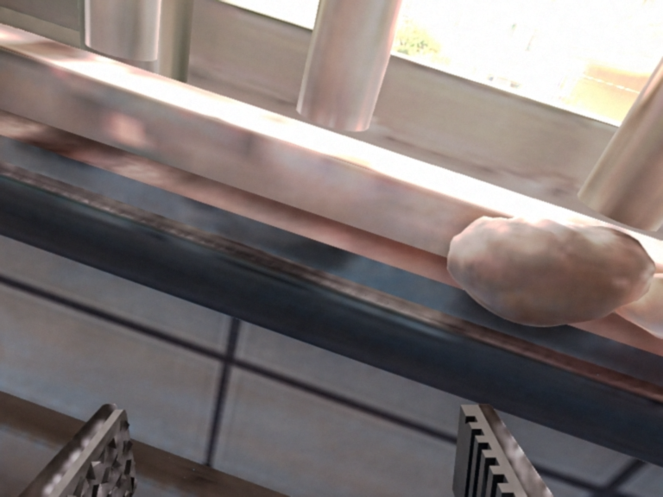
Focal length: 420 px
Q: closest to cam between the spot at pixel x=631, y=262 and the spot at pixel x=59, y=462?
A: spot at pixel x=59, y=462
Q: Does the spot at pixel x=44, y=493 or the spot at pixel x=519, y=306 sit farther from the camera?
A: spot at pixel x=519, y=306
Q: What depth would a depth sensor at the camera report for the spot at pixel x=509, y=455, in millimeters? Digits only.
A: 80
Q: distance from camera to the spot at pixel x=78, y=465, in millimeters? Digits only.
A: 79
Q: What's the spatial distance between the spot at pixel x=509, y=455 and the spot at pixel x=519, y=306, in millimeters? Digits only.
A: 40
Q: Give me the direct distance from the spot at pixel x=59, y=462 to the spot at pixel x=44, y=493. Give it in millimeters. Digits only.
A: 7
